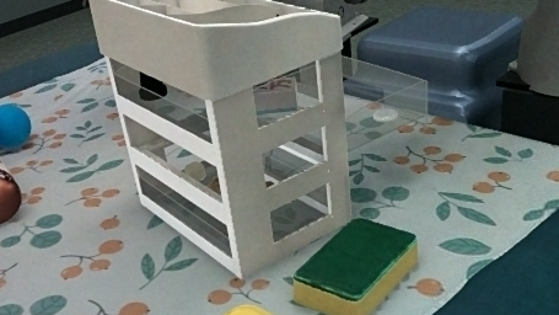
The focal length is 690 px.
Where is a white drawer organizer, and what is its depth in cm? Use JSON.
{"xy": [300, 113], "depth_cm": 63.4}
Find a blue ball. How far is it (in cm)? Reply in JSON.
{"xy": [12, 134], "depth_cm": 98.3}
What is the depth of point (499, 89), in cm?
109.9
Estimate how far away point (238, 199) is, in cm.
62.7
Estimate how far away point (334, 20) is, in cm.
61.5
